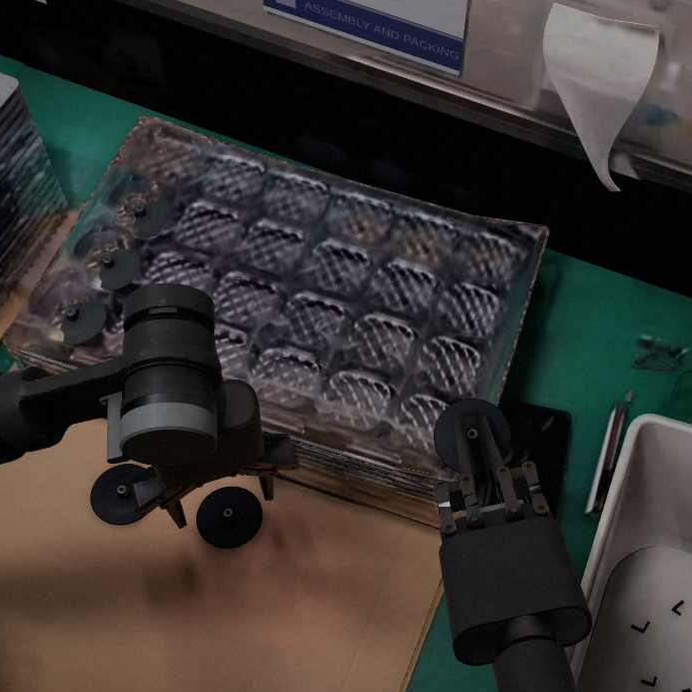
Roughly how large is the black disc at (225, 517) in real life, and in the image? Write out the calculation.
Actual span ~ 6.3 cm
Opposite edges: (196, 517), (262, 517)
Span in pixels = 262 - 196 = 66 px
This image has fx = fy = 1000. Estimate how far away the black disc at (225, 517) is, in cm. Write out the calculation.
Depth = focal length * actual span / span in pixels = 1000 * 6.3 / 66 = 95.5 cm
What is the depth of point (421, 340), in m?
1.03
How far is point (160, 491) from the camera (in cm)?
84.8
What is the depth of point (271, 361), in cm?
100.6
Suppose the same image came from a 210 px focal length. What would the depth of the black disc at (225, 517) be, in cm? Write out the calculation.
Depth = focal length * actual span / span in pixels = 210 * 6.3 / 66 = 20.0 cm
